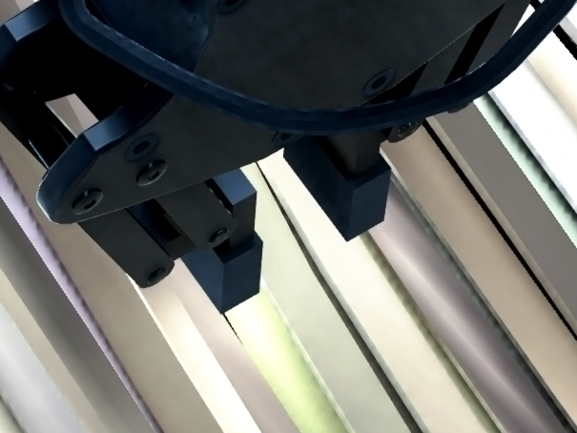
Q1. i need the depth for the pale beige strip at (536, 102)
Give it in m. A rough figure will do. Digits only.
A1. 0.57

Q2. i need the depth for pixel (203, 70)
Give it in m. A rough figure will do. Digits only.
A2. 0.43

Q3. i need the depth for pixel (259, 349)
Give it in m. A rough figure will do. Digits only.
A3. 0.56

